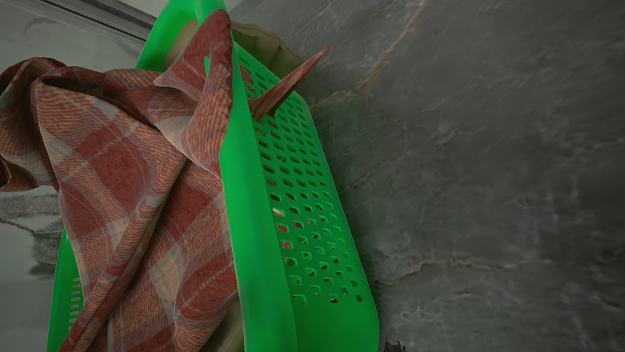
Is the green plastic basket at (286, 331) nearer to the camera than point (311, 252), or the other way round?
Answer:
green plastic basket at (286, 331)
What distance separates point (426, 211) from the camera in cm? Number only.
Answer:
16.6
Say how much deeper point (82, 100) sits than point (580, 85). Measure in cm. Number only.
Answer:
5.9
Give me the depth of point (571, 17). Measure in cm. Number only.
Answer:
13.3
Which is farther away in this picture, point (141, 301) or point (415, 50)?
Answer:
point (141, 301)
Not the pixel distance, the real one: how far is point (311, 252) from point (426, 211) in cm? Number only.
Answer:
6.3
